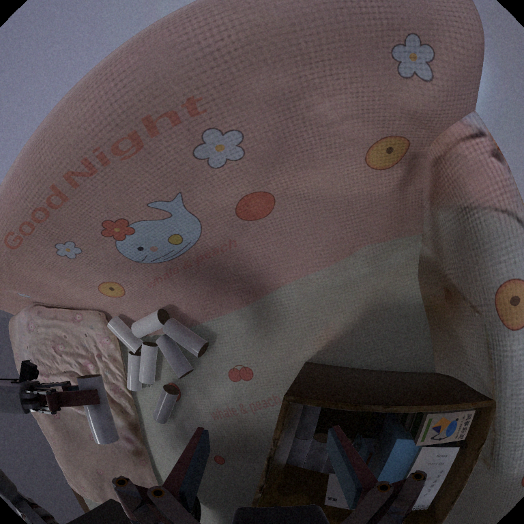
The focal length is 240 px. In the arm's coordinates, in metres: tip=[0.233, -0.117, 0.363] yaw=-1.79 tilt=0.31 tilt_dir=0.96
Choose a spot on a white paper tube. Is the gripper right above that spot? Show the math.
White paper tube: pixel (105, 435)
Where the gripper would land: (309, 353)
Gap right in the image ~ -0.242 m
Gap up in the image ~ -0.104 m
Image right, in the arm's axes = (cos(yaw), sin(yaw)) = (cos(-1.79), sin(-1.79)) = (-0.217, -0.976)
Image up, in the arm's axes = (-sin(yaw), cos(yaw)) = (0.976, -0.217)
Move = gap right * image right + gap up * image up = -0.242 * (-0.217, -0.976) + (-0.104) * (0.976, -0.217) = (-0.049, 0.259) m
Target = tip + move = (0.233, -0.117) + (-0.049, 0.259) = (0.184, 0.142) m
Distance to move = sqrt((-0.049)**2 + 0.259**2) = 0.264 m
Lined up (within 0.02 m)? 0.264 >= 0.02, so no
